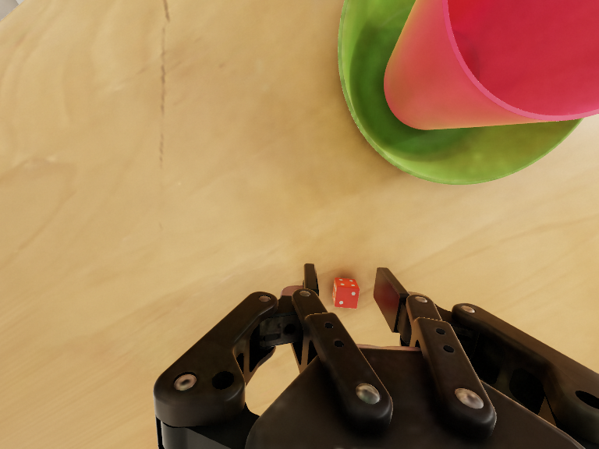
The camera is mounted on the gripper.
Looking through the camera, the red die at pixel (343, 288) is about 168 mm away.
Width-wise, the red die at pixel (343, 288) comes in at 17 mm.
